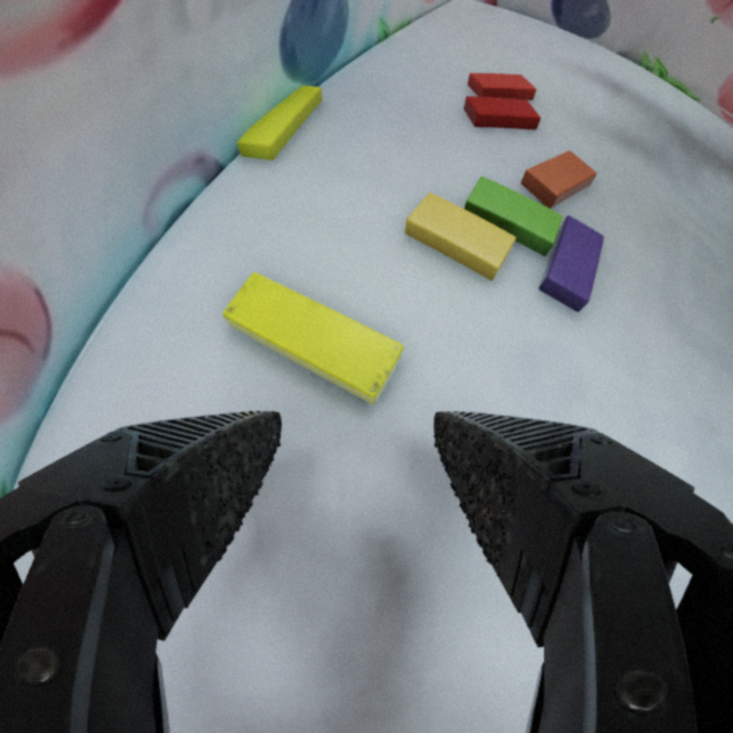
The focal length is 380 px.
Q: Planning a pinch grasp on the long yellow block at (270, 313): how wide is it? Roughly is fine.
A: Somewhere near 0.03 m.
